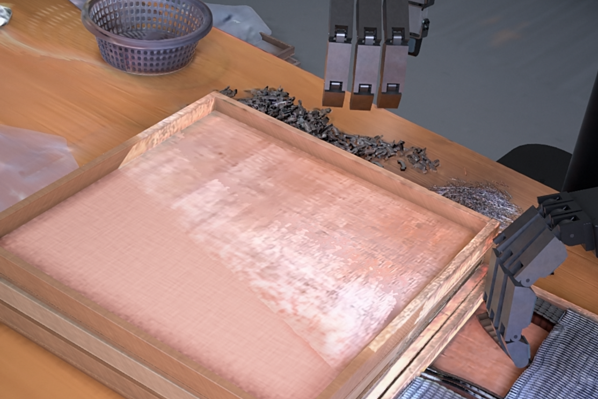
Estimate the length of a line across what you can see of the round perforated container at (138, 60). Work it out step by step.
Physical size ≈ 16.8 cm
Opposite edges: (88, 30), (210, 30)
Size in pixels = 210 - 88 = 122 px
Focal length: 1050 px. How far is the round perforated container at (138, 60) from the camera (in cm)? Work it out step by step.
Depth = focal length * physical size / size in pixels = 1050 * 16.8 / 122 = 144.6 cm
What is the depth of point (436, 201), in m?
1.174
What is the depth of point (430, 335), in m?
1.077
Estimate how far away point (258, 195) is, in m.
1.171
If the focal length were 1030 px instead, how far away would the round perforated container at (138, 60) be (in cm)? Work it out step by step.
Depth = focal length * physical size / size in pixels = 1030 * 16.8 / 122 = 141.8 cm
